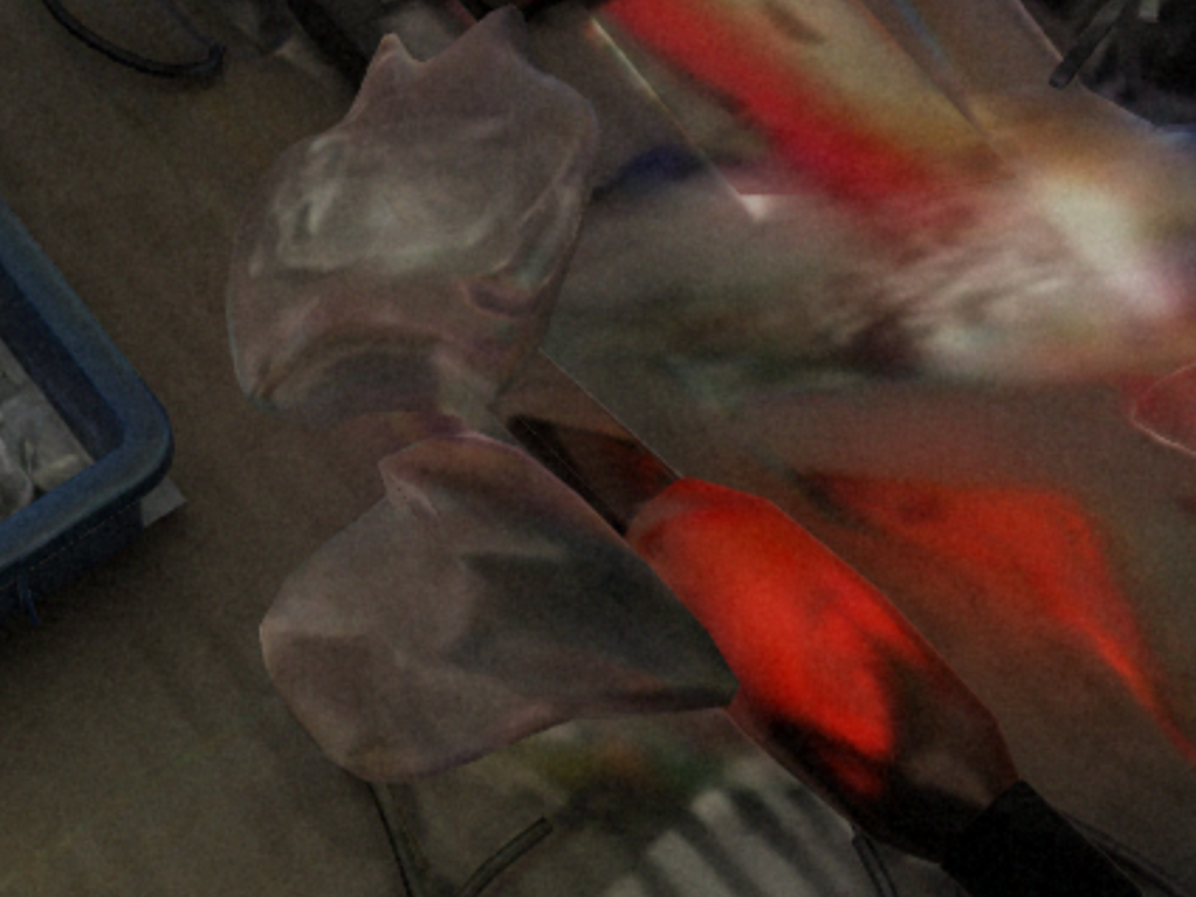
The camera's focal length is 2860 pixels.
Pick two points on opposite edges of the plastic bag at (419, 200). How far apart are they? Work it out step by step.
Real size: about 15.1 cm
Opposite edges: (343, 422), (482, 17)
Size in the image = sqrt((482 - 343)^2 + (422 - 17)^2) = 428 px
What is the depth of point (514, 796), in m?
0.944
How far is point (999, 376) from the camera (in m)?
1.020
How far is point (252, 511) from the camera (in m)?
0.999
